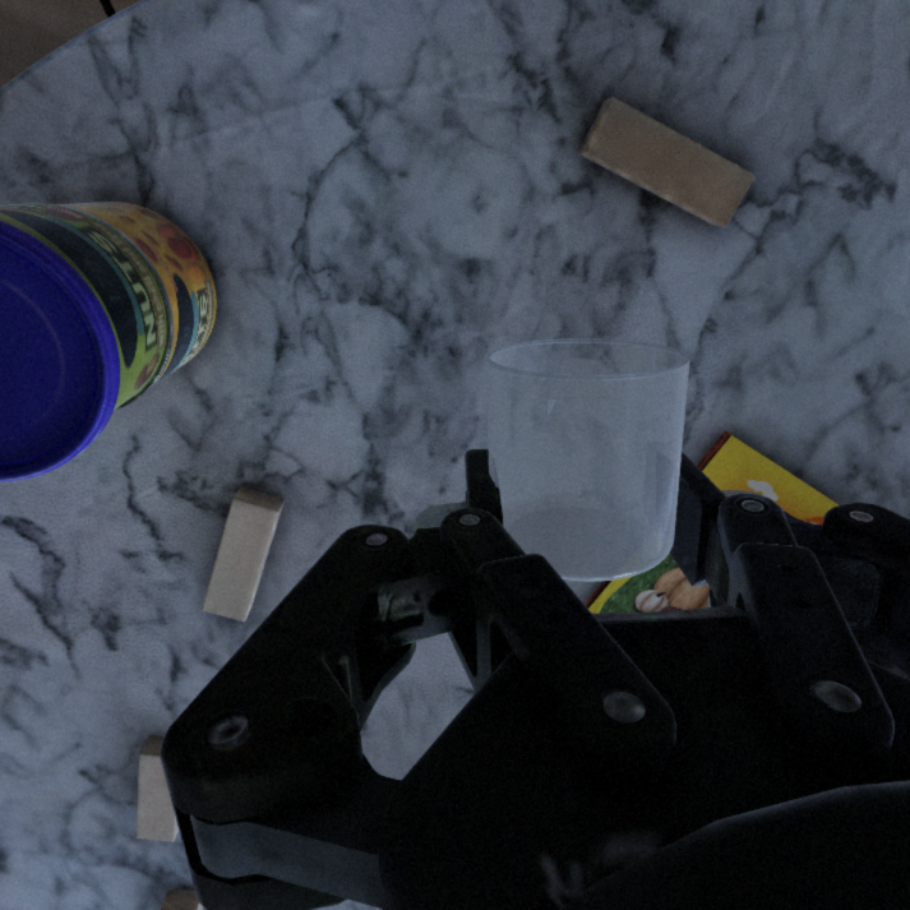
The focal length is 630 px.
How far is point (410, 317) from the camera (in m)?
0.320
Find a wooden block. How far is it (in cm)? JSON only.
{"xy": [234, 563], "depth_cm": 34.9}
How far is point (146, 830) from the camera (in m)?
0.417
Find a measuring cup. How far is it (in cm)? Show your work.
Position in the image: (560, 412)
Edges: (489, 460), (681, 460)
Apparent span = 681 - 489 = 192 px
Actual span ≈ 4.2 cm
Distance = focal length × actual span / apparent span = 630 × 4.2 / 192 = 13.8 cm
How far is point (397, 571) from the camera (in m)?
0.117
